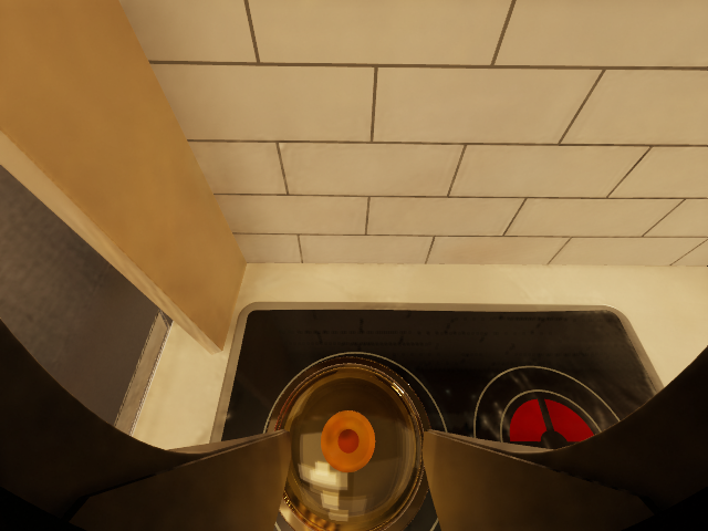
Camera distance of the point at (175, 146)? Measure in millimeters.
About 156 mm.

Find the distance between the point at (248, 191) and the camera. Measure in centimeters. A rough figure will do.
About 20 cm.

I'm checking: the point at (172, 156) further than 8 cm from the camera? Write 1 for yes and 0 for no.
1

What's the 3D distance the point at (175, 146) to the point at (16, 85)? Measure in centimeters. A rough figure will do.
About 7 cm.

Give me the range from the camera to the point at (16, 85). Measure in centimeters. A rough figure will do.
About 8 cm.

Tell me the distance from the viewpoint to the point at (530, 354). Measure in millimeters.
About 212 mm.

